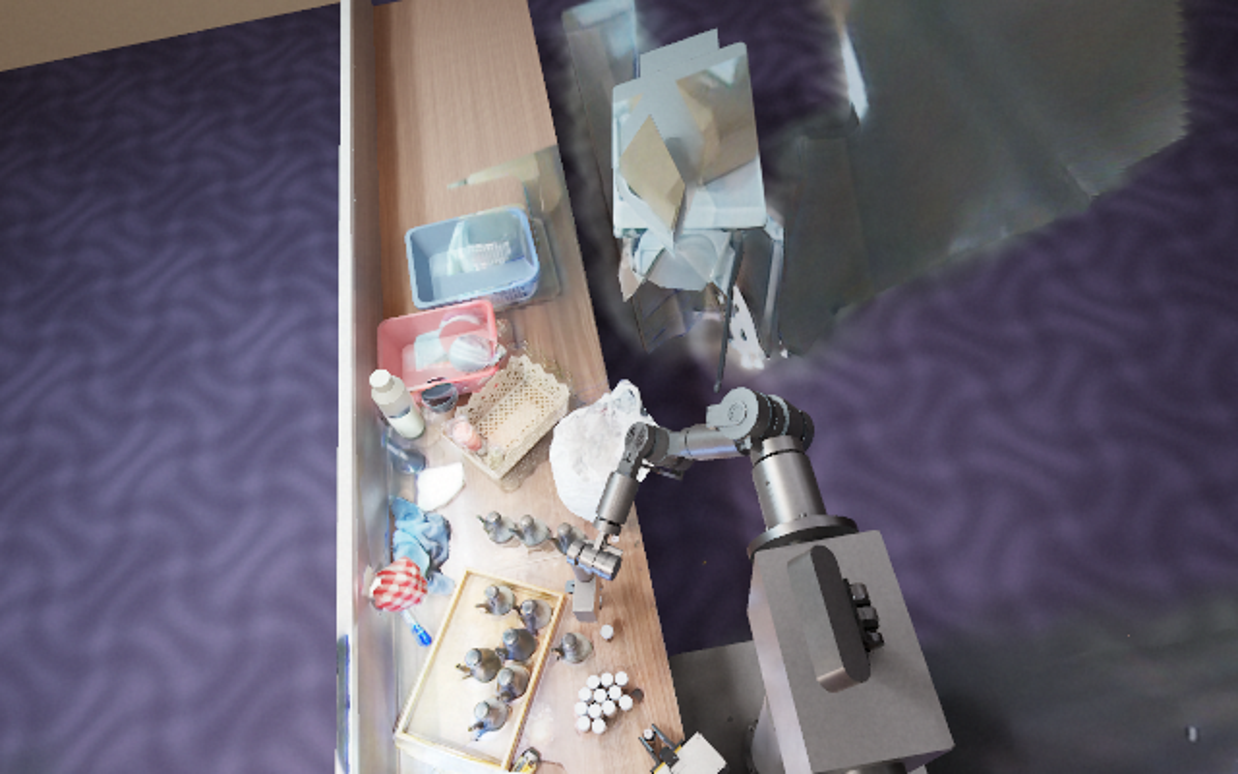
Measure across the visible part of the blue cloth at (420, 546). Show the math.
Actual size ~ 13.4 cm
Edge pixels: (393, 548), (450, 544)
Size in the image = sqrt((450 - 393)**2 + (548 - 544)**2) = 57 px
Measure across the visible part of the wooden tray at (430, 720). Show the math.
Actual size ~ 25.4 cm
Edge pixels: (431, 648), (537, 685)
Size in the image = sqrt((537 - 431)**2 + (685 - 648)**2) = 112 px
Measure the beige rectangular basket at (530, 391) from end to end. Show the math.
Actual size ~ 29.1 cm
Edge pixels: (468, 454), (549, 373)
Size in the image = sqrt((549 - 468)**2 + (454 - 373)**2) = 115 px
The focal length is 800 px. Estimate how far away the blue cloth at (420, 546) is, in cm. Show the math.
Distance from the camera = focal length * actual size / size in the image = 800 * 13.4 / 57 = 188.1 cm
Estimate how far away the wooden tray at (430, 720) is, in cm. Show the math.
Distance from the camera = focal length * actual size / size in the image = 800 * 25.4 / 112 = 181.4 cm
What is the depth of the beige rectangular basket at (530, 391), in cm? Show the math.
Distance from the camera = focal length * actual size / size in the image = 800 * 29.1 / 115 = 202.4 cm
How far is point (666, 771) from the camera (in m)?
1.555
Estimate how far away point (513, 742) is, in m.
1.635
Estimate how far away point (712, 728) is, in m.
1.938
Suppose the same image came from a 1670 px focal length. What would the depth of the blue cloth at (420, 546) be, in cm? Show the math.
Distance from the camera = focal length * actual size / size in the image = 1670 * 13.4 / 57 = 392.6 cm
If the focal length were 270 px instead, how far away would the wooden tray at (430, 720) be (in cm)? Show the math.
Distance from the camera = focal length * actual size / size in the image = 270 * 25.4 / 112 = 61.2 cm
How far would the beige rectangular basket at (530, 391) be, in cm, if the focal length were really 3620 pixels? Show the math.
Distance from the camera = focal length * actual size / size in the image = 3620 * 29.1 / 115 = 916.0 cm
